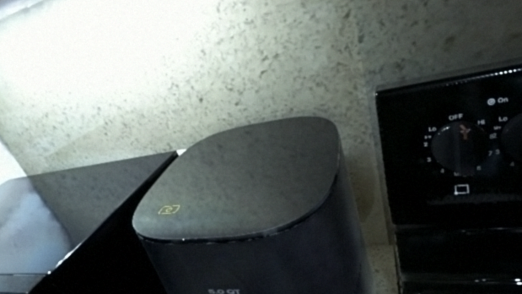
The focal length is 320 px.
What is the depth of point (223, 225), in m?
0.313
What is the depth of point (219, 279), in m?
0.326
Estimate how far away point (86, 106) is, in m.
0.644
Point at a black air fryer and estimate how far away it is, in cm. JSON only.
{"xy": [259, 227], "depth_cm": 29.2}
